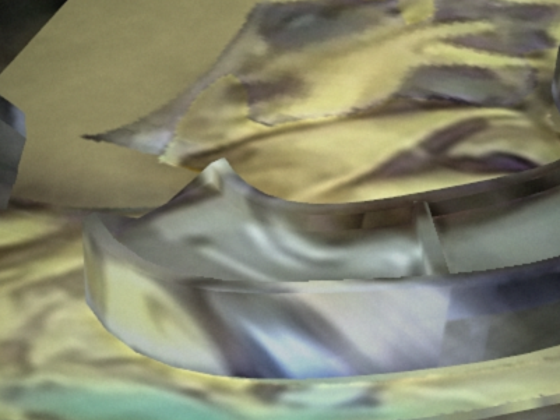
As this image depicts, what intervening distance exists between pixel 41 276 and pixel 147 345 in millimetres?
37

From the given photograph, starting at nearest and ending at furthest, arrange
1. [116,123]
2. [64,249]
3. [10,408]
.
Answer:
1. [10,408]
2. [64,249]
3. [116,123]

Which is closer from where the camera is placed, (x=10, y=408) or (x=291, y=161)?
(x=10, y=408)

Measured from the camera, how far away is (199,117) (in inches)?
22.61

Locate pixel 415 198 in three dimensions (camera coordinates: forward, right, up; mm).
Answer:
(516, 29, 2)

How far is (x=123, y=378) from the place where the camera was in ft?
1.63

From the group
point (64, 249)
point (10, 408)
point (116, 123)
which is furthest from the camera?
point (116, 123)

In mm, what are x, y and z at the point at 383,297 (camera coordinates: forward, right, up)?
(485, 21, -18)

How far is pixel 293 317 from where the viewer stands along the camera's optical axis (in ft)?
1.59

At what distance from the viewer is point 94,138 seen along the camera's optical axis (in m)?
0.57

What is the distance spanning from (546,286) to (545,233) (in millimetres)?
24

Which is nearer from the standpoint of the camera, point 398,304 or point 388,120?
point 398,304

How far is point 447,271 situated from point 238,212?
0.166ft

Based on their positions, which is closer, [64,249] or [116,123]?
[64,249]

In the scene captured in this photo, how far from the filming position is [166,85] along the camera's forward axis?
58.4 cm

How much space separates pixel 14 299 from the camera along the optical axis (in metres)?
0.52

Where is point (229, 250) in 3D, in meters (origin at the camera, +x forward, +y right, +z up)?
(0.506, -0.011, -0.009)

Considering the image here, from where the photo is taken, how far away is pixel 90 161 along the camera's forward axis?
0.56 meters

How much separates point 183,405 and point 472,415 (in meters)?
0.06

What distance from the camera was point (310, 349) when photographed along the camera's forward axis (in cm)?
49.4

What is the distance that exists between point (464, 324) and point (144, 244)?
6.9 cm

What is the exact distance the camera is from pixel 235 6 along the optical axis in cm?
61.5

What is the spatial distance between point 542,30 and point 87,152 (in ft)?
0.41
